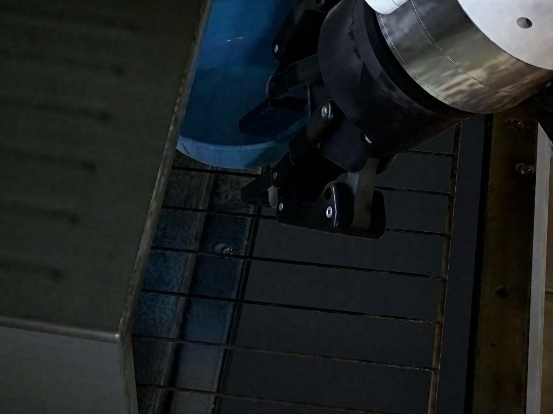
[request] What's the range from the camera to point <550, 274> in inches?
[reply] 78.1
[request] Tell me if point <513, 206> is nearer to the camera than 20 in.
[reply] No
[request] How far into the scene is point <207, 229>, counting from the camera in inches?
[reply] 30.8
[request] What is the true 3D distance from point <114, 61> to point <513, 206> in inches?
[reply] 11.8
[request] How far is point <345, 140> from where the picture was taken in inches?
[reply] 23.4
